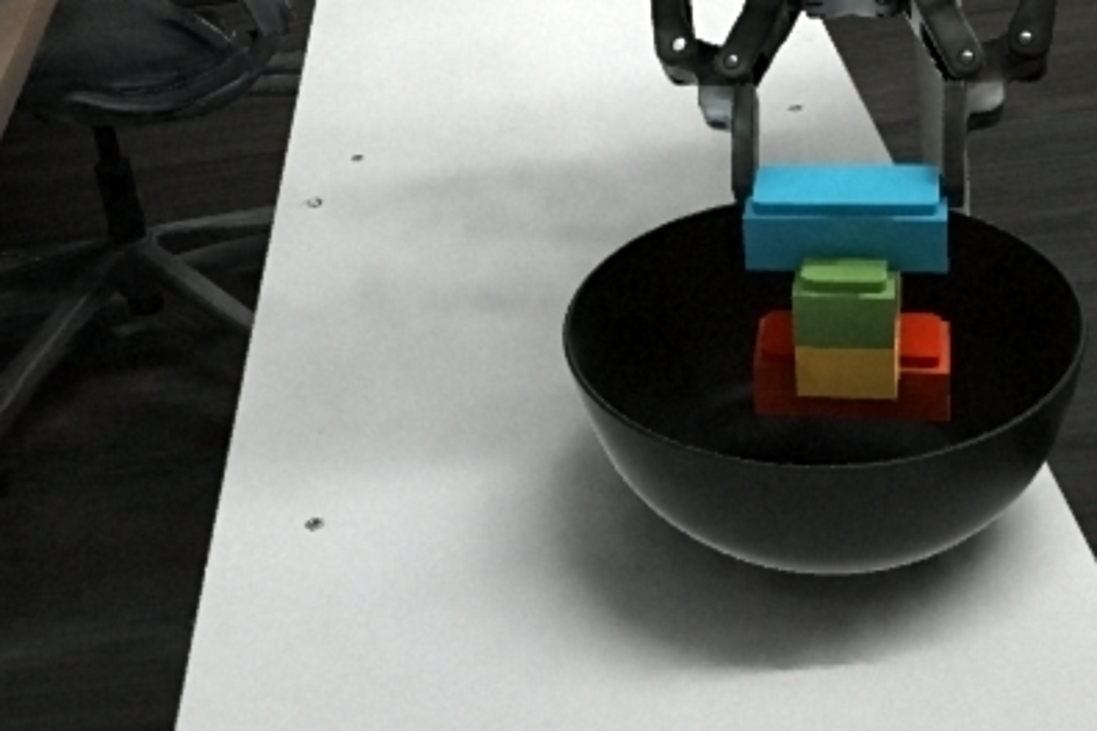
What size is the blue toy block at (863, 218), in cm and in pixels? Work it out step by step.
Actual size: about 6.3 cm
Endpoints: (742, 218), (946, 218)
Size in the image = 946 - 742 = 204 px
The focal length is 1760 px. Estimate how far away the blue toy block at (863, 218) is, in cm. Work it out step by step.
Distance from the camera = focal length * actual size / size in the image = 1760 * 6.3 / 204 = 54.4 cm
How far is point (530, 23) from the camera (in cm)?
103.9
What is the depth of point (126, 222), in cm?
229.0
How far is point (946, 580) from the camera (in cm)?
56.5
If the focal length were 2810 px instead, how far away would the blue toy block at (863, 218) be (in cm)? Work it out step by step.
Distance from the camera = focal length * actual size / size in the image = 2810 * 6.3 / 204 = 86.8 cm
